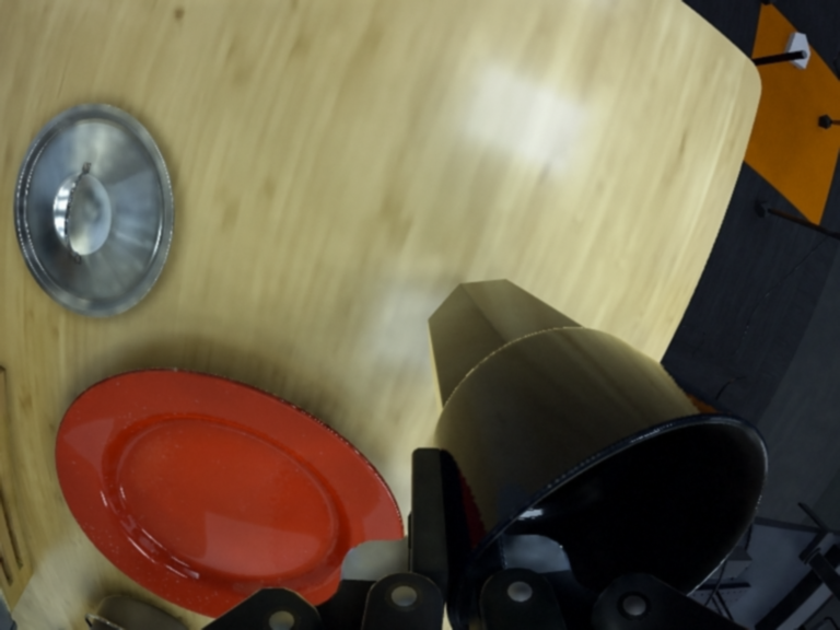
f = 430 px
**Is the gripper going to be short of the silver pot lid at pixel x=104, y=238 even after moving 4 centimeters in the direction it points?
1) Yes
2) No**
1

**Would you say the silver pot lid at pixel x=104, y=238 is left or right of the gripper?
1) left
2) right**
1

**on the wrist cam picture how far up or down is the silver pot lid at pixel x=104, y=238 from where the fingers aim
1) down: 4.9 centimeters
2) up: 4.9 centimeters**
2

